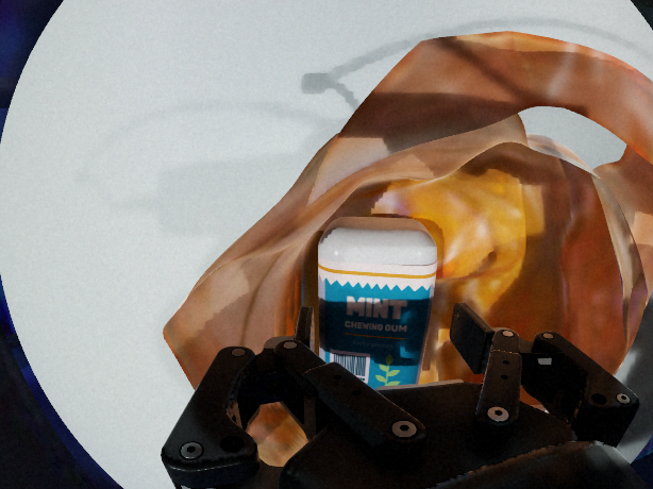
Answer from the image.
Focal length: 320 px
What's the distance from my viewpoint to the point at column 301, row 319 in inches? Return JSON.
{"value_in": 5.4}
Range to the point at column 649, row 263 in inches? Return JSON.
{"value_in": 3.2}
Could you estimate how far the point at column 516, row 203 is from the camera in inches? Return JSON.
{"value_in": 5.8}
How far is the point at column 205, row 251 from me, looking through this camera in inches? Return JSON.
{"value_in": 8.2}
